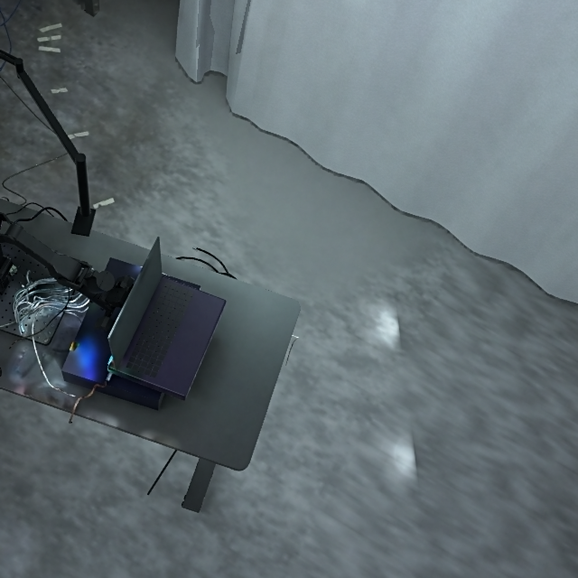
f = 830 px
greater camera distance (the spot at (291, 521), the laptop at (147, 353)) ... the spot at (291, 521)
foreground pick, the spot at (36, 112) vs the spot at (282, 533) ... the spot at (282, 533)
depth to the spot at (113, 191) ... 3.83 m
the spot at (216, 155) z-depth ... 4.01 m
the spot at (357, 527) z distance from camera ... 3.35 m
